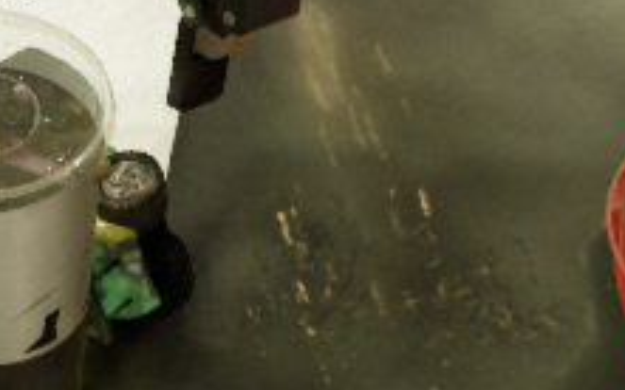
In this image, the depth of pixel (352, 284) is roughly 1.41 m.
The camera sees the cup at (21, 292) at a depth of 1.27 m.
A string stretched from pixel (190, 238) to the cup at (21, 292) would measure 0.17 m.
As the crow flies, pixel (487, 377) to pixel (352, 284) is 0.07 m.
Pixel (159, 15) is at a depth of 1.51 m.
